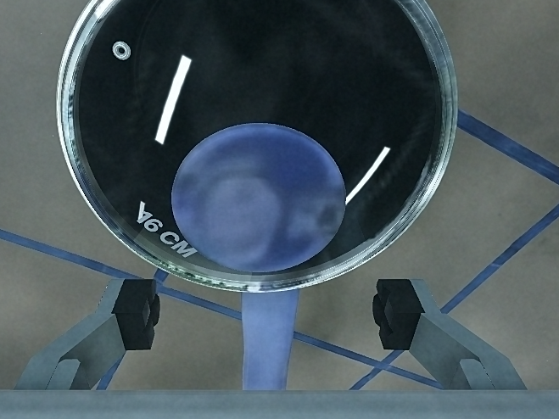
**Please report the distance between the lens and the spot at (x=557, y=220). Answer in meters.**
about 0.325 m

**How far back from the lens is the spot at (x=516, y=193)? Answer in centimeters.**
about 30.9 cm

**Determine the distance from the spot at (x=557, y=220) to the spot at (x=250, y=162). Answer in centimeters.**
about 29.8 cm

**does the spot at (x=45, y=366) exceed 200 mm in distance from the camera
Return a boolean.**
false

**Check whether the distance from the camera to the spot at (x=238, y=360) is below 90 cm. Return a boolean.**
true

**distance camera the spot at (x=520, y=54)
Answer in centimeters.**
about 25.1 cm

